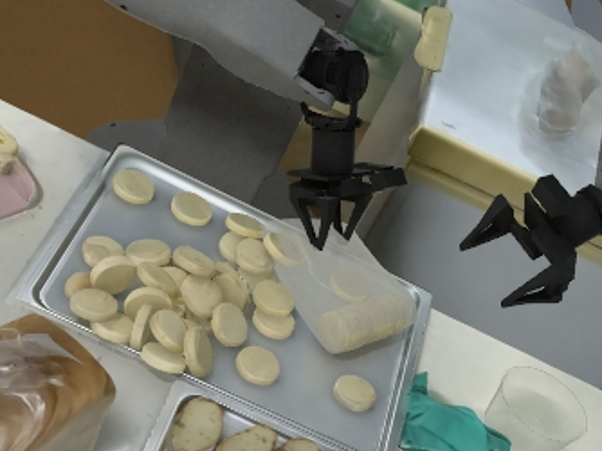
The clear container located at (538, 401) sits 1.58 meters from the camera.
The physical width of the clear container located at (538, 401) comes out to 0.12 meters.
